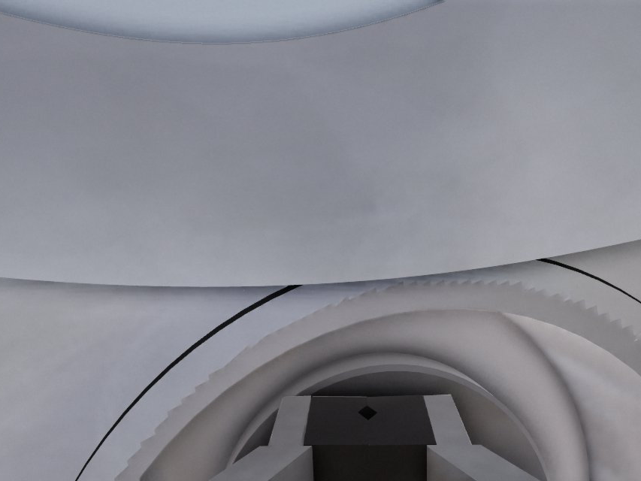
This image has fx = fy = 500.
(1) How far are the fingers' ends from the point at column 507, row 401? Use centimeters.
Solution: 3.5 centimeters
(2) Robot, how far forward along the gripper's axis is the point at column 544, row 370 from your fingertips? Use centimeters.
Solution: 1.9 centimeters
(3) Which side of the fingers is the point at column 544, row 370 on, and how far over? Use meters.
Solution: right by 0.039 meters
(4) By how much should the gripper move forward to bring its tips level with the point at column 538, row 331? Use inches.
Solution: 0.4 inches
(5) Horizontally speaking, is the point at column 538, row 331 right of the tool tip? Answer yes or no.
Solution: yes
